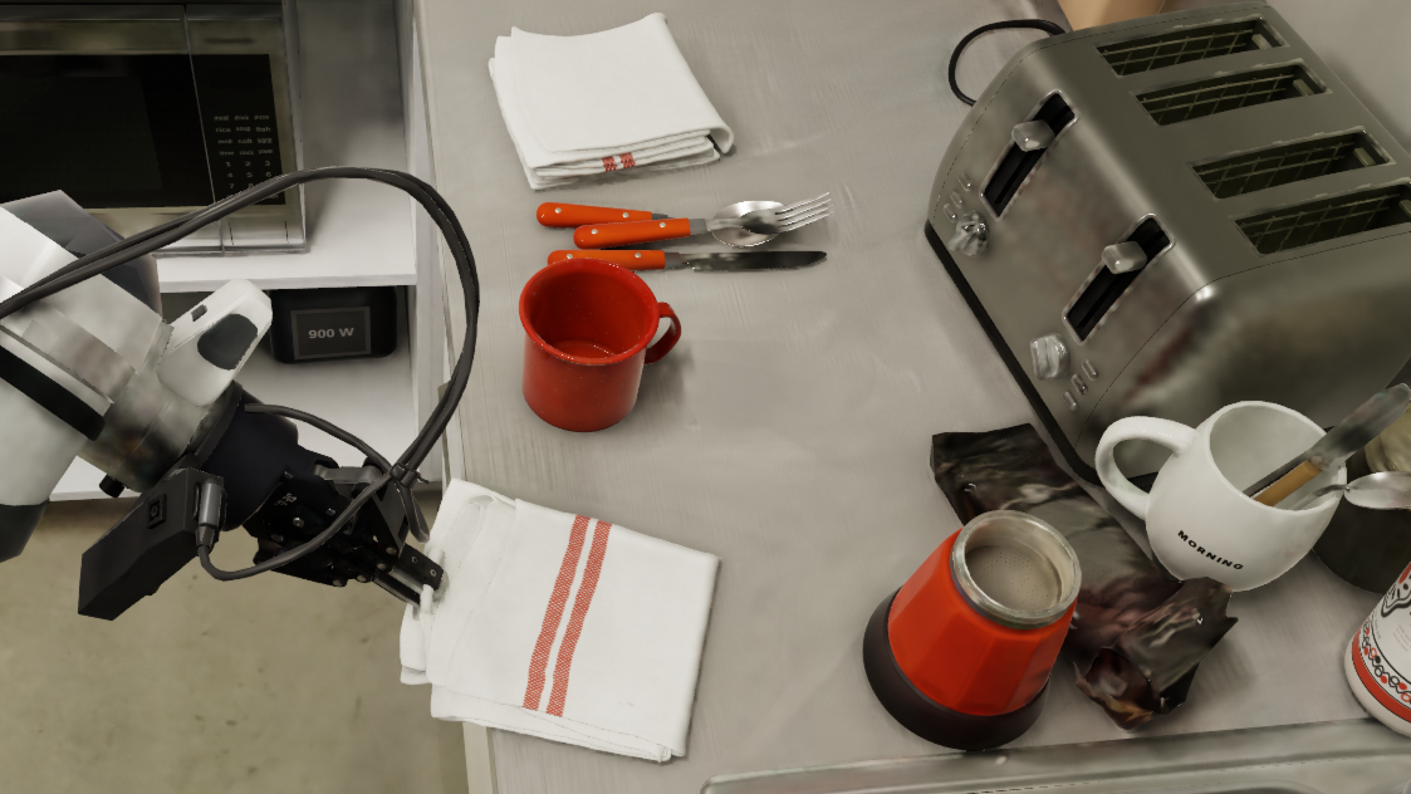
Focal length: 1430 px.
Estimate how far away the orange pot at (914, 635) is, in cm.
84.7
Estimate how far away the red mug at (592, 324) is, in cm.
94.8
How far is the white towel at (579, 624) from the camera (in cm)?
86.7
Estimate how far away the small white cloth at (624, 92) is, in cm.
117.0
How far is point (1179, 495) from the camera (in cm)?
87.9
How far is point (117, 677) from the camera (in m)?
1.834
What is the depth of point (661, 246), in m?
1.071
